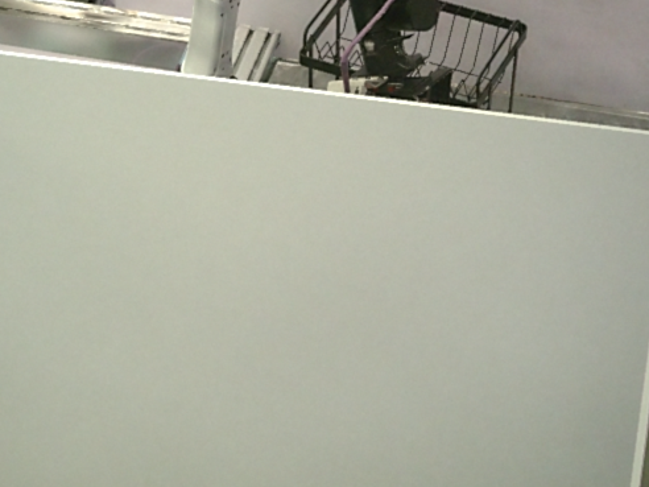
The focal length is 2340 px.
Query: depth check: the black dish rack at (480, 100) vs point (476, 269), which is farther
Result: black dish rack at (480, 100)
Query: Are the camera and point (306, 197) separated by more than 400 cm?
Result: Nope
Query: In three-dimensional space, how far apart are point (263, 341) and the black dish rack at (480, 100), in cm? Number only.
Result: 95
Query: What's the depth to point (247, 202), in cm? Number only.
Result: 218
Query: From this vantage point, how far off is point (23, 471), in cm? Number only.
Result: 250
